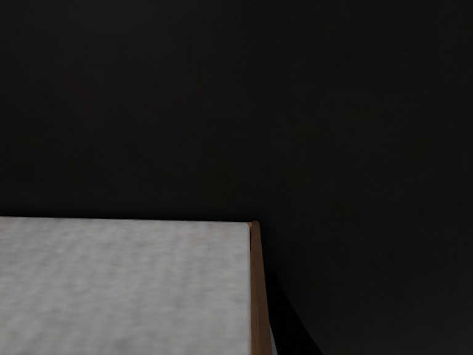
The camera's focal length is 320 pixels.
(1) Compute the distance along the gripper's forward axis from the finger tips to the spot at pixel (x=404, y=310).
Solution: 0.8 cm.
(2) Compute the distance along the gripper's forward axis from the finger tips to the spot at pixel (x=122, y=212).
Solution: 0.6 cm.
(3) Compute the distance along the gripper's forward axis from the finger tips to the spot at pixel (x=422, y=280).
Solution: 0.6 cm.
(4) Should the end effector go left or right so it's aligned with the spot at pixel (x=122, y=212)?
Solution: Left, as far as I can tell.
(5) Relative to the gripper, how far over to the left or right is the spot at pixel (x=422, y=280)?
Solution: That's 7.2 cm right.
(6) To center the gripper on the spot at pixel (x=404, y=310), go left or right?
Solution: Right!
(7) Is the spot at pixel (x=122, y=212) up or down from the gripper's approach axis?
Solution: Move up.
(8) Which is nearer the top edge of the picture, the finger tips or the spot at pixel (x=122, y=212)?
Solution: The spot at pixel (x=122, y=212) is closer to the top edge than the finger tips.
